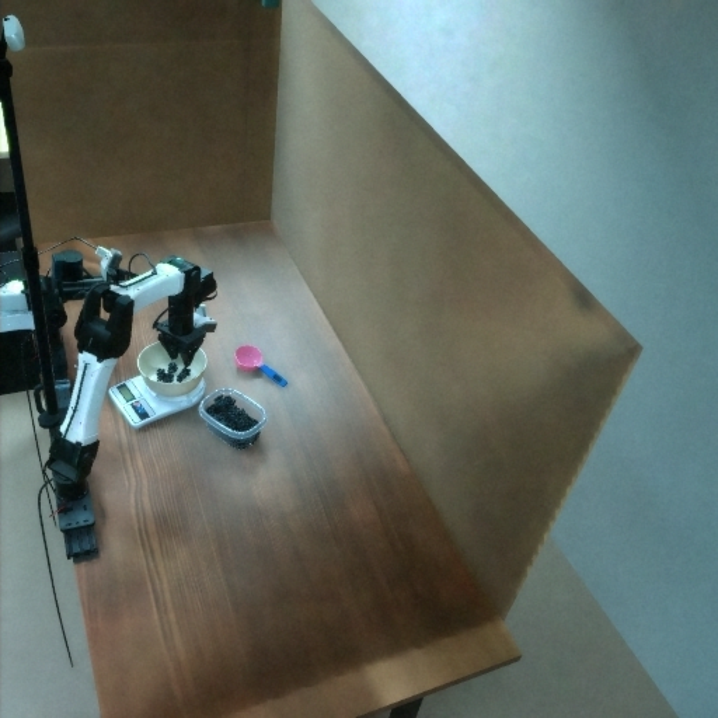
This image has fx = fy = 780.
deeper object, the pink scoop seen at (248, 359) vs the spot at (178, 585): pink scoop seen at (248, 359)
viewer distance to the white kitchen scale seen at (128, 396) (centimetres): 194
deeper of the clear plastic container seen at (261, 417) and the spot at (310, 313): spot at (310, 313)
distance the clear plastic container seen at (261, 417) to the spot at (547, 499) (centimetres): 76
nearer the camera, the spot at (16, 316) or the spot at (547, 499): spot at (547, 499)
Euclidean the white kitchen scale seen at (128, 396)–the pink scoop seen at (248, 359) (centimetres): 34
